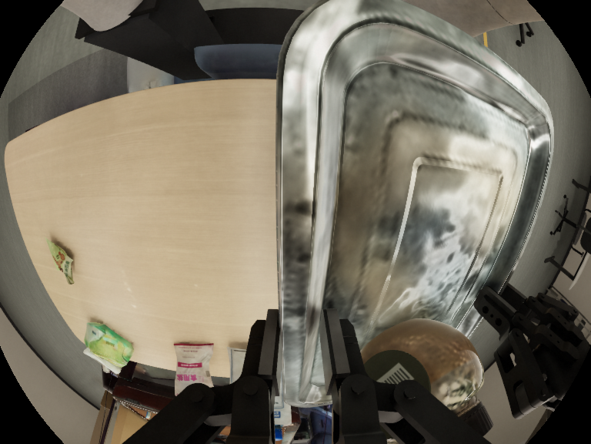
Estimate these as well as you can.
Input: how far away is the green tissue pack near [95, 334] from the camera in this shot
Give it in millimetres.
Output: That's 347 millimetres.
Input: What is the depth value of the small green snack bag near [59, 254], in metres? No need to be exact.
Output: Its depth is about 0.27 metres.
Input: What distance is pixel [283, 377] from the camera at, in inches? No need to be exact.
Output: I'd say 4 inches.
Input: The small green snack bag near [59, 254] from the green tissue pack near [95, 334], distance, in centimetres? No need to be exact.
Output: Somewhere around 23 centimetres.
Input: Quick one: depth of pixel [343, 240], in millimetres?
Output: Around 87 millimetres.
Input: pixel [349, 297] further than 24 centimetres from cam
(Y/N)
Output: N.
